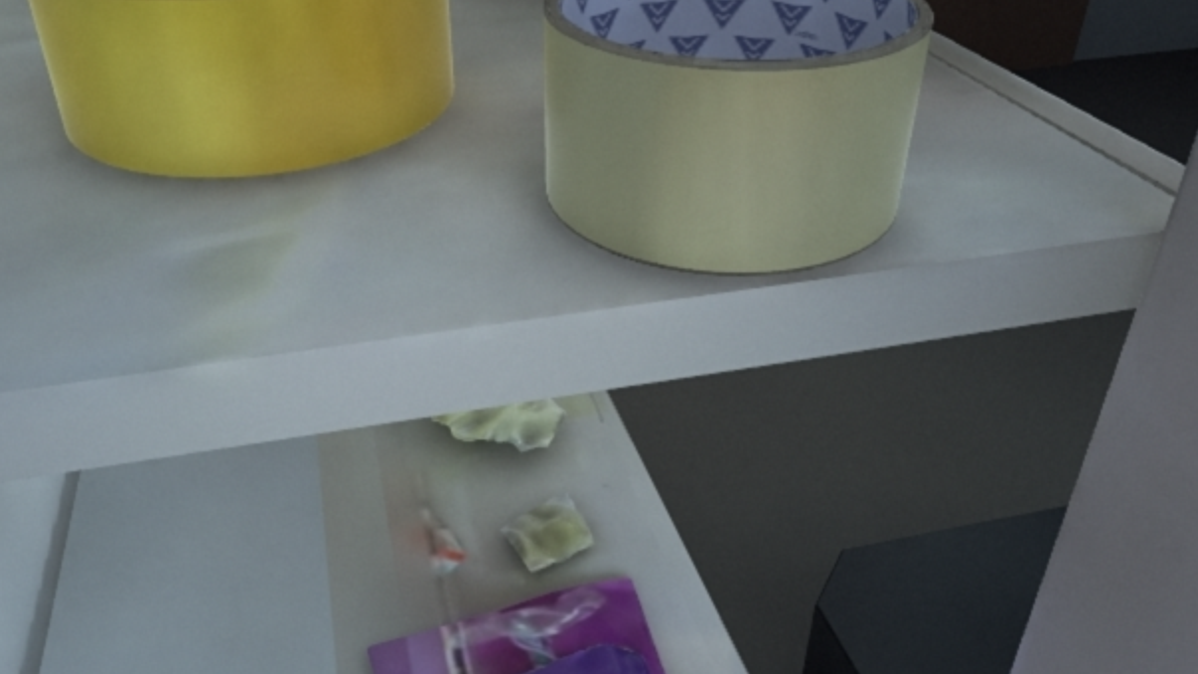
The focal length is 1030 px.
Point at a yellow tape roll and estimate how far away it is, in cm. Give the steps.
Location: (279, 46)
Edge pixels: (44, 54), (448, 23)
Apparent size = sqrt((448 - 44)^2 + (54 - 23)^2) = 405 px
Actual size ≈ 10.2 cm
Distance from the camera = focal length * actual size / apparent size = 1030 * 10.2 / 405 = 25.9 cm
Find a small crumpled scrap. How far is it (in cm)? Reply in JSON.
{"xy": [539, 527], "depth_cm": 71.3}
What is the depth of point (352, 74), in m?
0.255
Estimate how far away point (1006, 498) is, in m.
1.514
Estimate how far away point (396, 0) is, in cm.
25.7
